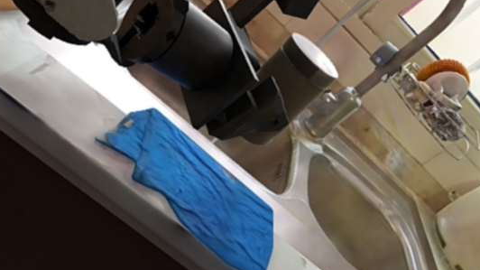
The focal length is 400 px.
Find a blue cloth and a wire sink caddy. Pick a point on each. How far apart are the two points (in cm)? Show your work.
Blue cloth: at (180, 175), depth ≈ 42.4 cm
Wire sink caddy: at (394, 74), depth ≈ 68.6 cm
Offset in the image plane ≈ 37.4 cm
Depth offset = 68.6 - 42.4 = 26.2 cm
Total distance = sqrt(offset in the image plane^2 + depth offset^2) = sqrt(37.4^2 + 26.2^2) = 45.7 cm
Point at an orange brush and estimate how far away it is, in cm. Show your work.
Position in the image: (450, 94)
Opposite edges: (431, 62), (463, 99)
Size in pixels = sqrt((463 - 431)^2 + (99 - 62)^2) = 49 px
True size ≈ 8.3 cm
Distance from the camera = focal length * true size / size in pixels = 400 * 8.3 / 49 = 67.8 cm
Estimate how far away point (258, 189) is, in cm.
51.8
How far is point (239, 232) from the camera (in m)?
0.433
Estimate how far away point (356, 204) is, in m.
0.838
